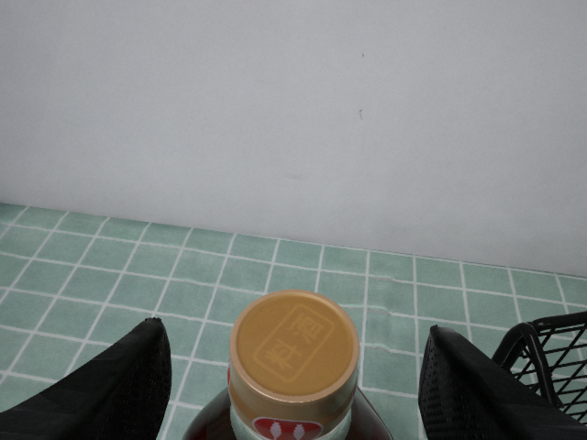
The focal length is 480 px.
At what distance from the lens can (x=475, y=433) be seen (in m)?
0.09

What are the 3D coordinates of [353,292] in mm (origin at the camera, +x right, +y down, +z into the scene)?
(58, 70, 456)

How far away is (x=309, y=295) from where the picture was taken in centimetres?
12.8

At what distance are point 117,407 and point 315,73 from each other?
12.83 inches

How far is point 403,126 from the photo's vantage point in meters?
0.40

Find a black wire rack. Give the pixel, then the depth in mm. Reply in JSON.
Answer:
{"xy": [507, 347], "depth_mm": 157}

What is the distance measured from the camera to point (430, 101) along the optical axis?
37.6cm

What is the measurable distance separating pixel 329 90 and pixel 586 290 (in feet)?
1.05

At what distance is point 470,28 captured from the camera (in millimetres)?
335

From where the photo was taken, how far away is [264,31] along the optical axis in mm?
358

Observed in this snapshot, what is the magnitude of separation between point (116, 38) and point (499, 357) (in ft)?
1.18

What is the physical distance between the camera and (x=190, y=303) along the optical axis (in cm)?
44.2

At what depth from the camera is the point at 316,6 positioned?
340mm

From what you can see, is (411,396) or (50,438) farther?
(411,396)

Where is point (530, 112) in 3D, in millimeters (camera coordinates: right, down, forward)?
(184, -84, 370)

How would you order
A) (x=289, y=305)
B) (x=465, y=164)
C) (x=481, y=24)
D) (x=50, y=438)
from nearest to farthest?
(x=50, y=438) < (x=289, y=305) < (x=481, y=24) < (x=465, y=164)

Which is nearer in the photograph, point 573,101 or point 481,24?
point 481,24

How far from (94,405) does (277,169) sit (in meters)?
0.37
